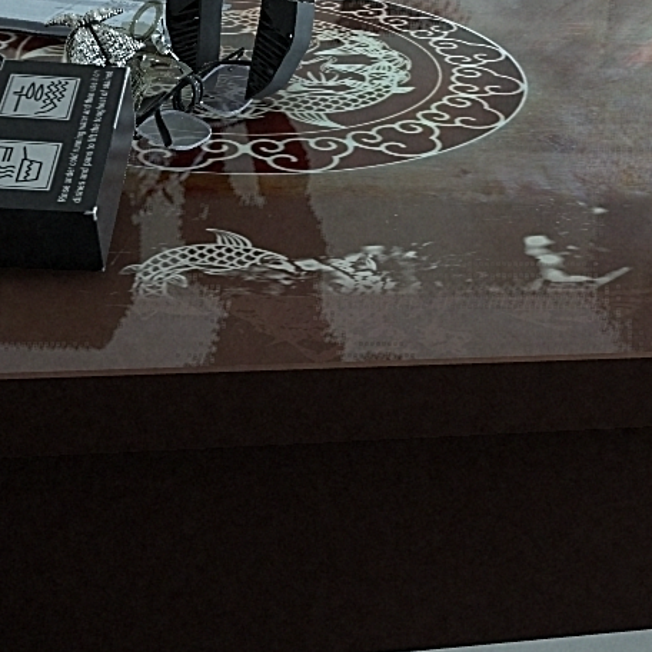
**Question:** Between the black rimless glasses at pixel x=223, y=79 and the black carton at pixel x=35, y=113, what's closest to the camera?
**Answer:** The black carton.

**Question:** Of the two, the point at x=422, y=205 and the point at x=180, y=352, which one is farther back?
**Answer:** The point at x=422, y=205.

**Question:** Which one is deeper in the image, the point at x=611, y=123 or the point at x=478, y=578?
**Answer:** The point at x=611, y=123.

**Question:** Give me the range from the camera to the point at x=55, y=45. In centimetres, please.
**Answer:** 75.9 cm.

